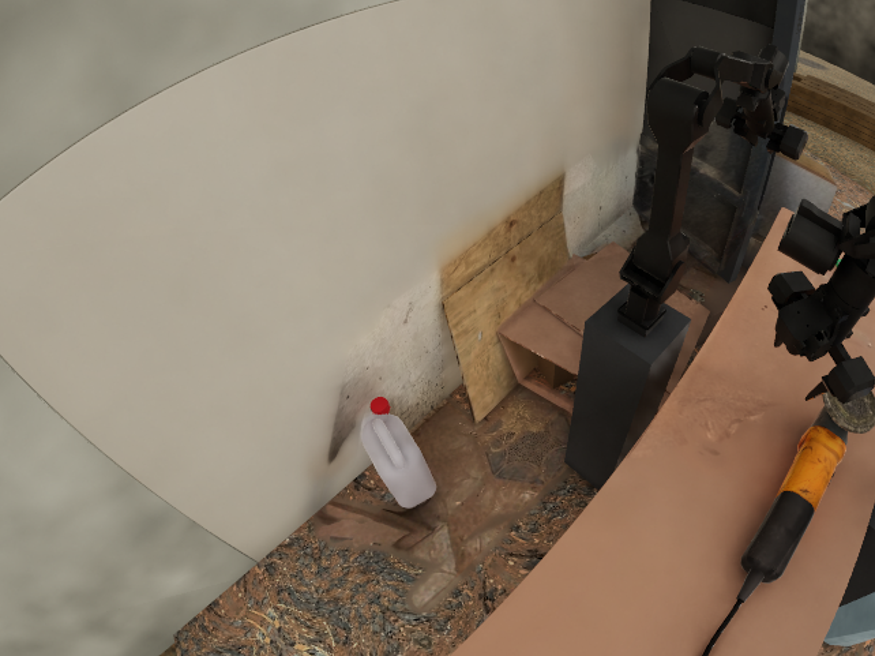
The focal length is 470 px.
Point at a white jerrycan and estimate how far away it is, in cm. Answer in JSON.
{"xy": [398, 469], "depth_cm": 100.9}
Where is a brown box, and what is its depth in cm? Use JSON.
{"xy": [541, 341], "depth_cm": 123.5}
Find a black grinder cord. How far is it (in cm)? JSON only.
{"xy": [710, 645], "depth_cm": 41.5}
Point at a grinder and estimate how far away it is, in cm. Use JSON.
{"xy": [829, 435], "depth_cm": 50.0}
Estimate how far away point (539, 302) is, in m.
1.318
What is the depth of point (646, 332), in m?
0.738
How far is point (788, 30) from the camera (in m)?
0.733
